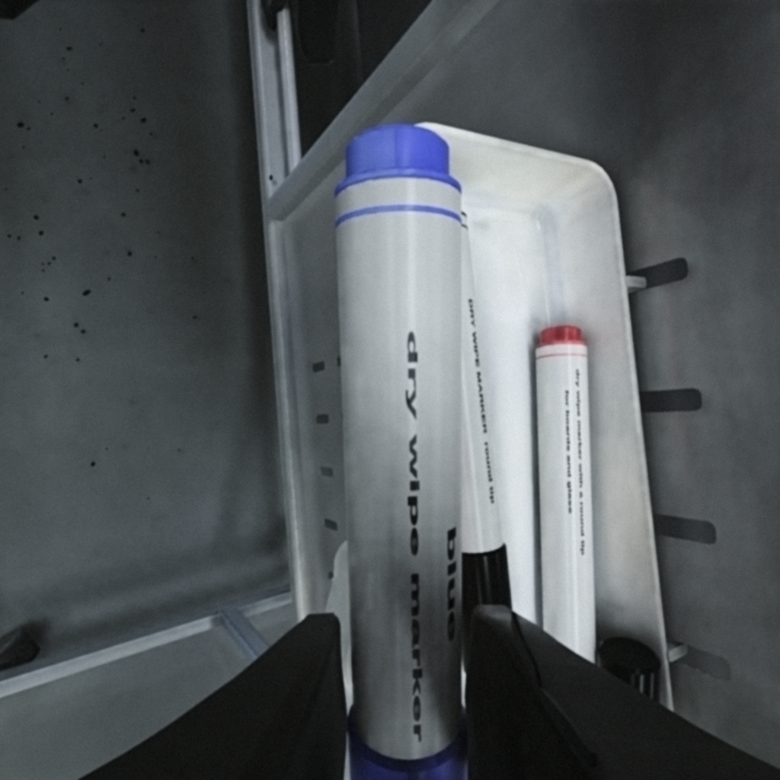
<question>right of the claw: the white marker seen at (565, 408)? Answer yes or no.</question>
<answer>Yes</answer>
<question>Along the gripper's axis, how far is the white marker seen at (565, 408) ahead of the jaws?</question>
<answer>83 millimeters</answer>
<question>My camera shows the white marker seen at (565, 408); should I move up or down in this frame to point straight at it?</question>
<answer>Up</answer>
